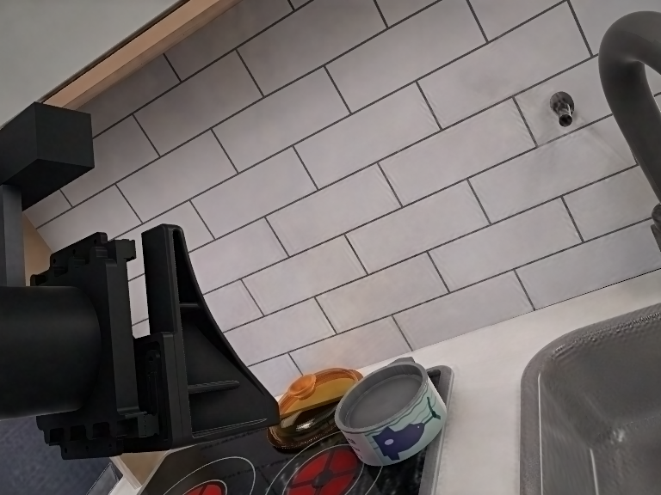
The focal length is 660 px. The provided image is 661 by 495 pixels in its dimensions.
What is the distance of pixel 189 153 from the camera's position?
0.493m

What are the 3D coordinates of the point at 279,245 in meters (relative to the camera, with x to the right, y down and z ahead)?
(-0.039, -0.002, 0.508)

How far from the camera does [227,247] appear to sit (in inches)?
20.51

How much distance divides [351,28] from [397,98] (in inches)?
2.08

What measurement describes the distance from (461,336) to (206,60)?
272 millimetres

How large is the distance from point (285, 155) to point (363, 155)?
5.7cm

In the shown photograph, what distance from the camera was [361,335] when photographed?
52.5cm

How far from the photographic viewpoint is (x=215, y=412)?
0.321 metres

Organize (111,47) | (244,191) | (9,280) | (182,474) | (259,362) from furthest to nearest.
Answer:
(259,362), (182,474), (244,191), (111,47), (9,280)

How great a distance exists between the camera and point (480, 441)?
1.254 feet

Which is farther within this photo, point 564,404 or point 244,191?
point 244,191

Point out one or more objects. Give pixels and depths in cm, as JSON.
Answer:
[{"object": "round grey container", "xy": [397, 399], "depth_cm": 42.0}]

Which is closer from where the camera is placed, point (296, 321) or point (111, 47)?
point (111, 47)

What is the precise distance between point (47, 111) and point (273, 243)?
0.248 m

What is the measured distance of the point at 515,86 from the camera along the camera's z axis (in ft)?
1.357

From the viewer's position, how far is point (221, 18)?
44.3cm

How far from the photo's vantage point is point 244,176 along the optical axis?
0.490 meters

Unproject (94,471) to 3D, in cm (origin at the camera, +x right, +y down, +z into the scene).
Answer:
(-26.8, 25.4, 75.4)
